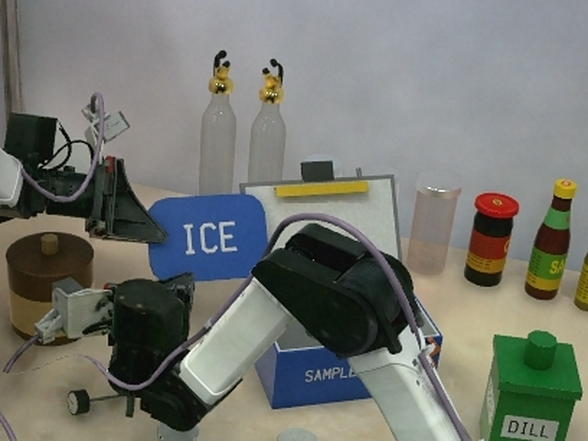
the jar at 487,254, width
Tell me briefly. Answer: About 0.06 meters, judging by the image.
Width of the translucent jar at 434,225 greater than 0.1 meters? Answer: no
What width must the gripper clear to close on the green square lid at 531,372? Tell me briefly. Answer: 0.10 meters
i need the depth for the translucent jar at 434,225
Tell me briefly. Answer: Somewhere near 1.58 meters.
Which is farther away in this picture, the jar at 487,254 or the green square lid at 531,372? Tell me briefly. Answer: The jar lies farther out.
